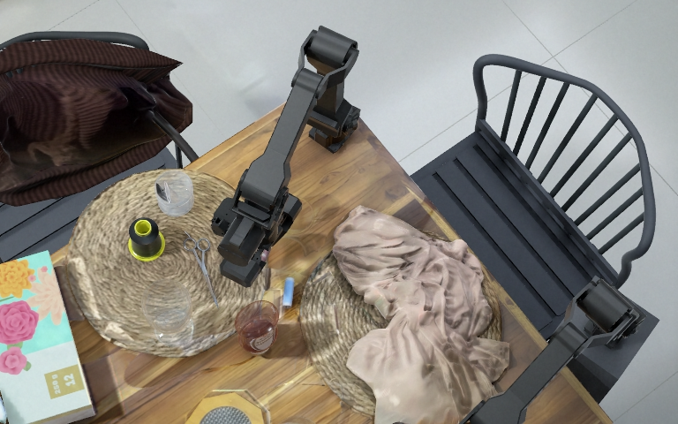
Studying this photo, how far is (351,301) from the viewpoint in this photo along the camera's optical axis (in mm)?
2608

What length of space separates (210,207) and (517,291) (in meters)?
0.683

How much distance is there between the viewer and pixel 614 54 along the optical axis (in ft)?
12.127

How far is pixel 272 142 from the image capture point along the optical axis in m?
2.337

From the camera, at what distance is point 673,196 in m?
3.551

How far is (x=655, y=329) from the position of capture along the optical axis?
3417mm

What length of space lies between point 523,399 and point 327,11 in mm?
1703

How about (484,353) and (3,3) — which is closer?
(484,353)

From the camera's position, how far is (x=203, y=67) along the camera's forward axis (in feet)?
11.898

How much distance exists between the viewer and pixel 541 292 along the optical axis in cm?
295.4

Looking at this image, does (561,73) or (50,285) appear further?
(561,73)

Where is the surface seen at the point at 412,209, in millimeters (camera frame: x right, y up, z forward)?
(136, 4, 2689)

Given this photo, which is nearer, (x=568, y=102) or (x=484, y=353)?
(x=484, y=353)

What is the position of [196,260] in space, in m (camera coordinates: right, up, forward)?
(-0.256, -0.087, 2.625)

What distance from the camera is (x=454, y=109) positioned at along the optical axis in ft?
11.860

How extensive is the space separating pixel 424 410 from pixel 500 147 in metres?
0.729

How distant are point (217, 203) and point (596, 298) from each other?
76.8cm
